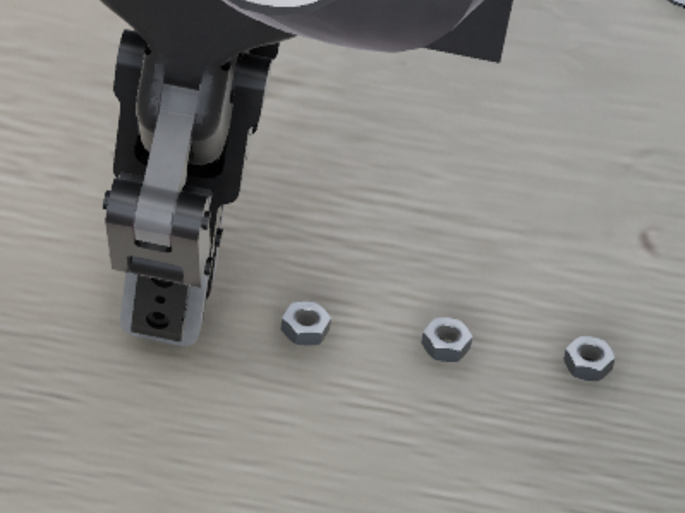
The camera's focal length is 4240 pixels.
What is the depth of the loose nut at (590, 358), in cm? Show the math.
Actual size: about 1.4 cm
Edge pixels: (563, 358), (614, 358)
Apparent size = 614 - 563 = 51 px
Depth = focal length * actual size / apparent size = 4240 * 1.4 / 51 = 116.4 cm
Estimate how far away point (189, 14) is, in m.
1.052
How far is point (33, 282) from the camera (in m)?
1.182
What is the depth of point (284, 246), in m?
1.202
